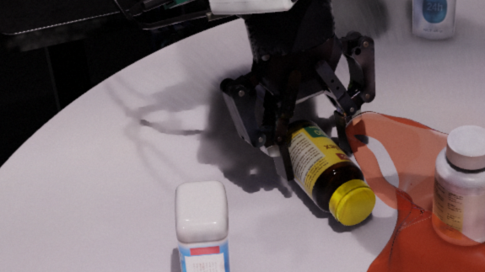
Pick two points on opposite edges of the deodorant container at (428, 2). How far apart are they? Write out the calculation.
True size: about 4.7 cm
Edges: (412, 6), (456, 9)
Size in the image = sqrt((456 - 412)^2 + (9 - 6)^2) = 44 px
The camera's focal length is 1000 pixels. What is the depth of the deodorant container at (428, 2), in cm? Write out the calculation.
Depth = focal length * true size / size in the image = 1000 * 4.7 / 44 = 106.8 cm
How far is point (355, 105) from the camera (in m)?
0.888
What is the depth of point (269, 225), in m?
0.881
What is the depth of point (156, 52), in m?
1.087
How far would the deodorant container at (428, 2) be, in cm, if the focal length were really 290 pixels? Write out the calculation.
Depth = focal length * true size / size in the image = 290 * 4.7 / 44 = 31.0 cm
